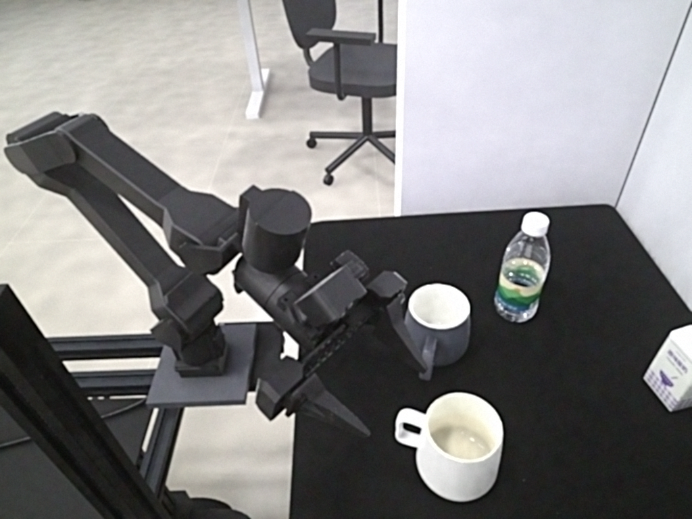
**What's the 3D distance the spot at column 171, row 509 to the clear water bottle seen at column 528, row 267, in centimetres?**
88.3 centimeters.

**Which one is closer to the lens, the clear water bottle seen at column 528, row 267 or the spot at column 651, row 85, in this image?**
The clear water bottle seen at column 528, row 267.

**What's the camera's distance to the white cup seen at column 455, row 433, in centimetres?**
64.0 centimeters.

